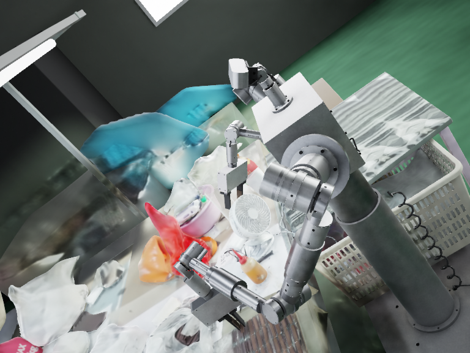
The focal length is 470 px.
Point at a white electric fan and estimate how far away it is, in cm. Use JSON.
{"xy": [247, 226], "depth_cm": 176.0}
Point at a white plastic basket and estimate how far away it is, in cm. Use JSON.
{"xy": [453, 174], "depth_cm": 154.1}
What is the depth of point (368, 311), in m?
1.861
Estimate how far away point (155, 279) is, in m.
2.139
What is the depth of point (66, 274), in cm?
276.3
